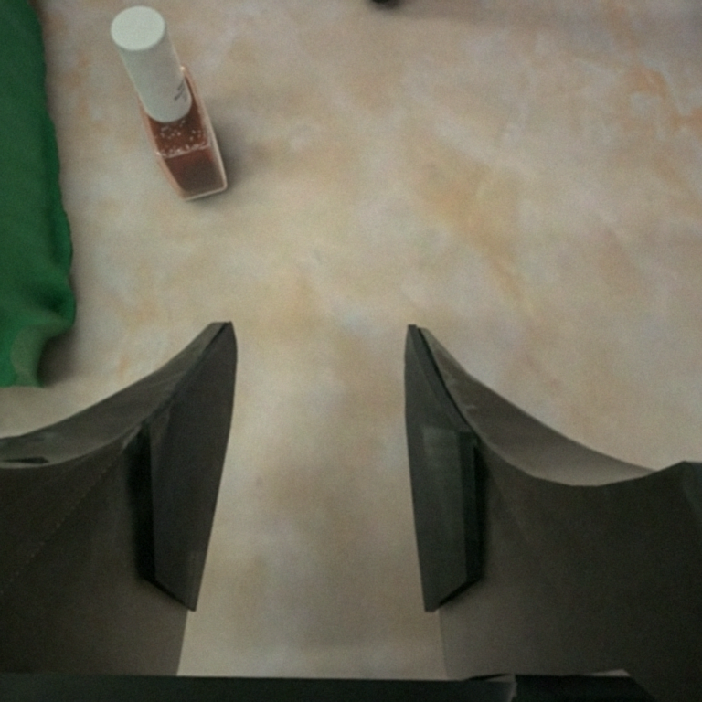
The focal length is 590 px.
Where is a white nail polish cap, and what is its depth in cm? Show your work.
Location: (138, 38)
Endpoints: (129, 74), (176, 53)
Span in the image = sqrt((176 - 129)^2 + (74 - 53)^2) = 51 px
Real span: about 1.5 cm
Depth = focal length * real span / span in the image = 590 * 1.5 / 51 = 17.4 cm
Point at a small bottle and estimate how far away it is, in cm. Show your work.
Location: (201, 162)
Endpoints: (149, 144), (211, 123)
Span in the image = sqrt((211 - 149)^2 + (144 - 123)^2) = 65 px
Real span: about 2.2 cm
Depth = focal length * real span / span in the image = 590 * 2.2 / 65 = 20.0 cm
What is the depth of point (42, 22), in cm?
24.0
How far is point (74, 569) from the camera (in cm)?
7.0
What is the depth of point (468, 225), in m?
0.222
